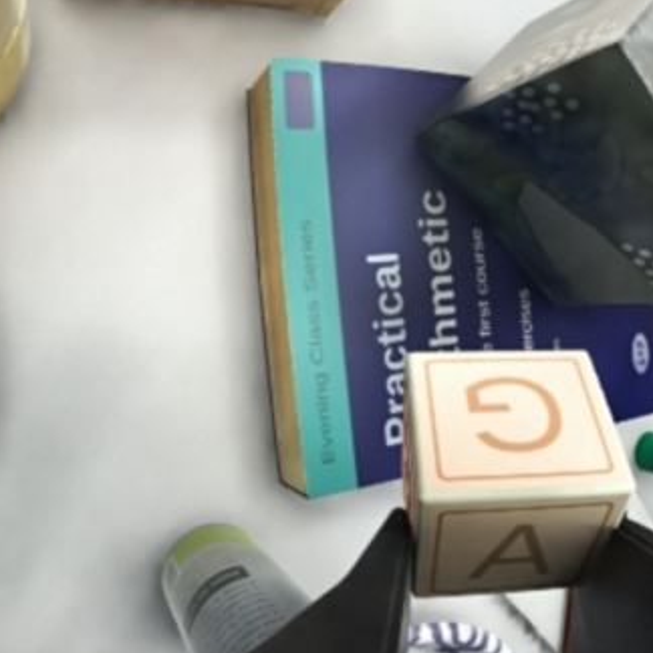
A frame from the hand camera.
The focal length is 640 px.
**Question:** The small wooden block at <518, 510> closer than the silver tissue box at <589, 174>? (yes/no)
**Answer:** Yes

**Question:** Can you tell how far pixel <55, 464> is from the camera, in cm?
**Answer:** 26.4 cm

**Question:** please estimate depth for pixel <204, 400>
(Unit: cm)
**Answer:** 29.0 cm

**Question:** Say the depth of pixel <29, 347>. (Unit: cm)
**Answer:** 26.1 cm

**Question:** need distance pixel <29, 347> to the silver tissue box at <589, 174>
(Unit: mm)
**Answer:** 240 mm

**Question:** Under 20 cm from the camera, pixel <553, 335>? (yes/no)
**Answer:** No

